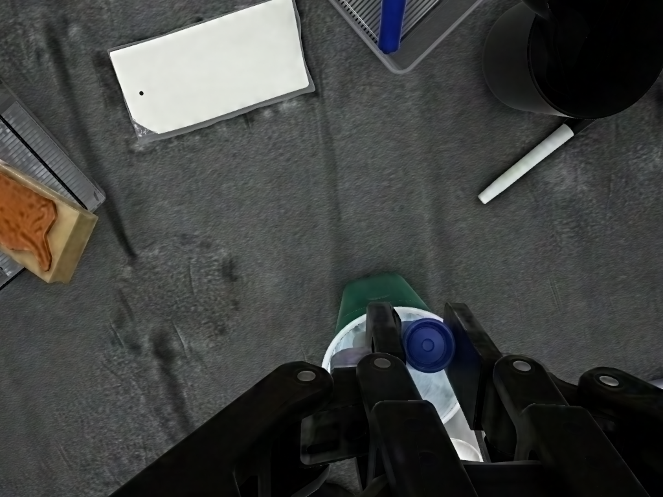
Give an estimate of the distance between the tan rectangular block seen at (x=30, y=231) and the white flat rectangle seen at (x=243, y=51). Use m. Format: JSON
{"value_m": 0.195}
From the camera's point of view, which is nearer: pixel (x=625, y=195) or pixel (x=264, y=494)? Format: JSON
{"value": "pixel (x=264, y=494)"}
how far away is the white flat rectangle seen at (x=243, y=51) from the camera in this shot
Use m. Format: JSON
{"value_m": 0.384}
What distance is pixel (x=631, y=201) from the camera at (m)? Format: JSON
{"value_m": 0.434}
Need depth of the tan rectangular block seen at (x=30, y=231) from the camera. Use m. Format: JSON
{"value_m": 0.354}
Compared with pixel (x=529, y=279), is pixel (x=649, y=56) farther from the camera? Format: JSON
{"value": false}
